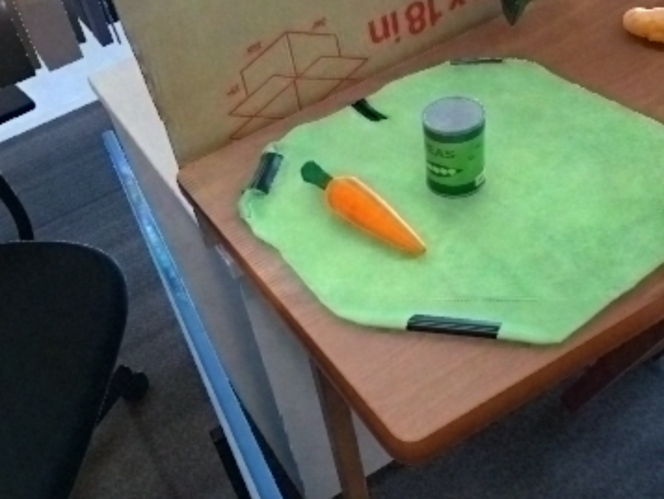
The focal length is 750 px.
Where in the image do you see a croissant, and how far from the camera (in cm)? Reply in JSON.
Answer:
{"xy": [650, 23], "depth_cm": 67.0}

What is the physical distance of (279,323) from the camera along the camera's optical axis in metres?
0.839

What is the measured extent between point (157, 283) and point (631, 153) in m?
1.152

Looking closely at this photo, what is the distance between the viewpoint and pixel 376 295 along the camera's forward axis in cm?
50.9

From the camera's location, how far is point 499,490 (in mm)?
1151

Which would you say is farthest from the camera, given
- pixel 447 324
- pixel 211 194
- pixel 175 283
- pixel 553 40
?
pixel 553 40

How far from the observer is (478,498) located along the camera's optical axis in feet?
3.760

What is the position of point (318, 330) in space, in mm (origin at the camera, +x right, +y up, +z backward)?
(-10, -53, -496)

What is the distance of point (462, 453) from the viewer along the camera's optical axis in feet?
3.938

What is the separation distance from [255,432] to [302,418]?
333mm

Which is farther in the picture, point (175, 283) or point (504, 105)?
point (504, 105)

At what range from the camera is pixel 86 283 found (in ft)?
3.060

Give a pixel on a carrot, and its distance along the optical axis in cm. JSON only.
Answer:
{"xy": [359, 202], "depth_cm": 54.1}

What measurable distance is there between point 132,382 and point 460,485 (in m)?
0.574

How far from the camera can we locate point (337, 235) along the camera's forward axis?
1.823 ft

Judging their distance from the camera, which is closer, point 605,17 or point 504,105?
point 504,105

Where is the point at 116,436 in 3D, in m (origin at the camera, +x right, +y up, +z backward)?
(-0.381, -0.328, -1.296)

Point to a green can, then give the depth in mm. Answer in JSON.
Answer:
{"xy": [456, 134], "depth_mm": 527}

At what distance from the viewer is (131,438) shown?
1289mm

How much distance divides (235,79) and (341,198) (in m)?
0.170

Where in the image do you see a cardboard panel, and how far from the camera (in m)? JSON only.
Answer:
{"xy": [274, 8], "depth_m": 0.631}
